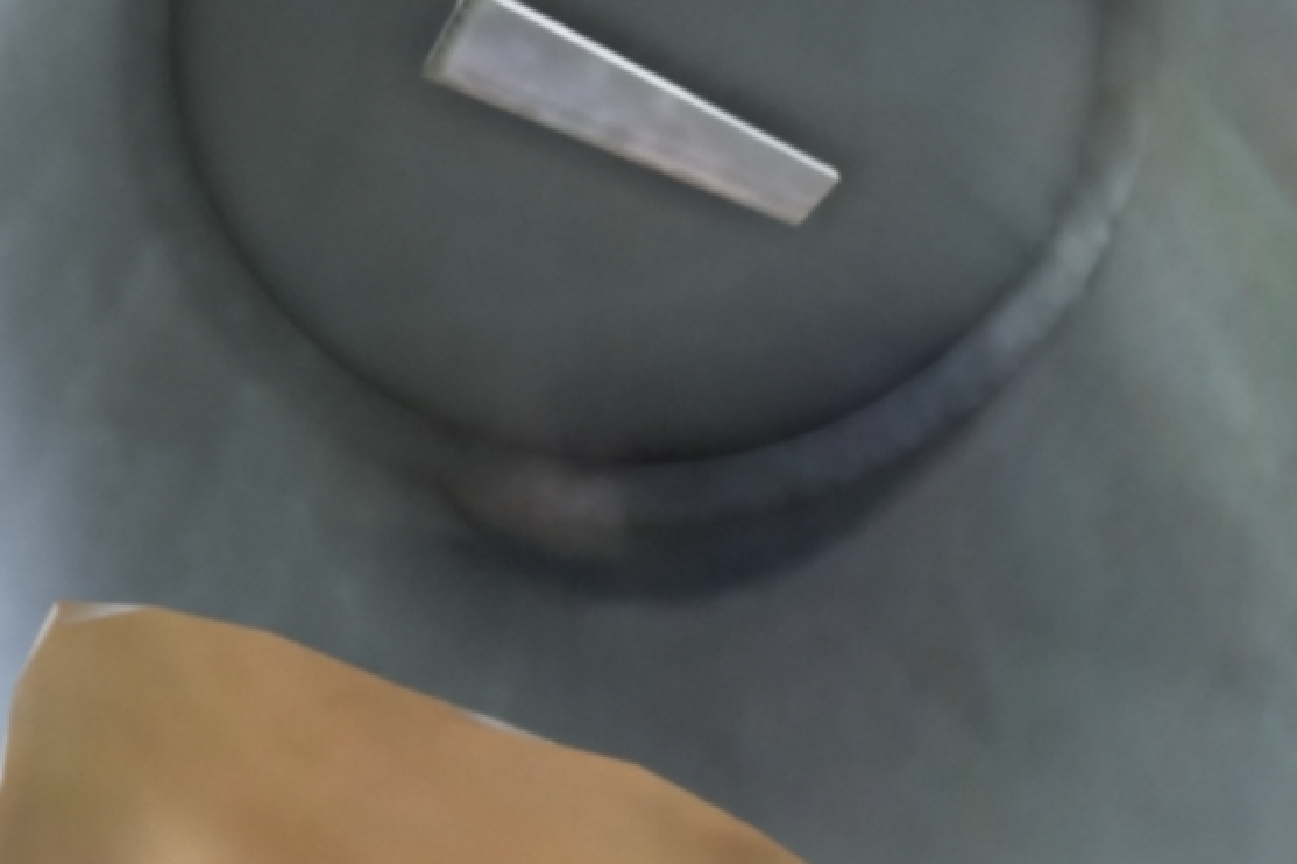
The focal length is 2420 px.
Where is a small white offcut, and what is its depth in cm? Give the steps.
Location: (478, 54)
Endpoints: (444, 26), (811, 209)
Span in the image = √((811 − 444)² + (209 − 26)²) = 410 px
Actual span ≈ 3.7 cm
Distance = focal length × actual span / span in the image = 2420 × 3.7 / 410 = 21.8 cm
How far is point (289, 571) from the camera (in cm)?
21.1
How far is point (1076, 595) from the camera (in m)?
0.201
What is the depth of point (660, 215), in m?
0.225
